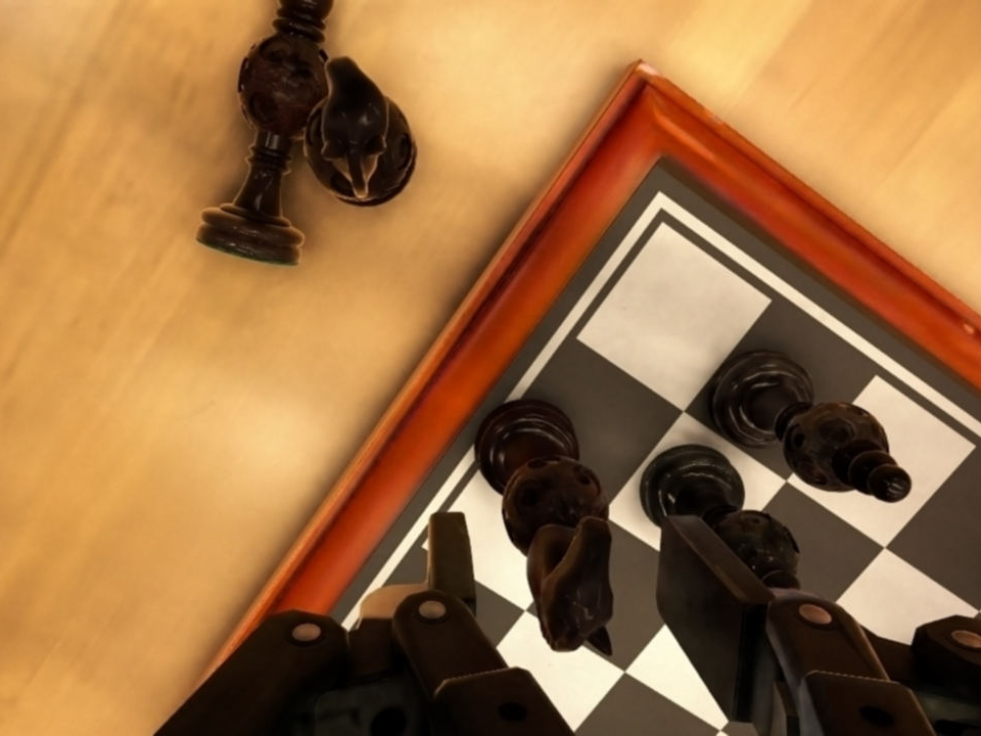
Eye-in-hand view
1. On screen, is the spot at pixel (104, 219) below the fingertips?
no
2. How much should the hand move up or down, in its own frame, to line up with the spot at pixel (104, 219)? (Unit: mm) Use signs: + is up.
65
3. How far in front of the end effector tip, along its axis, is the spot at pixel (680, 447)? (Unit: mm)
70
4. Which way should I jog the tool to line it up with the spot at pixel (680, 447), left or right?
right
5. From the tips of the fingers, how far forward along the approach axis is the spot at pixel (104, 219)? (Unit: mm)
89
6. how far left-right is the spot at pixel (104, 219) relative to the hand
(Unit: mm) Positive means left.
125
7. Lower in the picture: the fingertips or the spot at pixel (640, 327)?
the fingertips
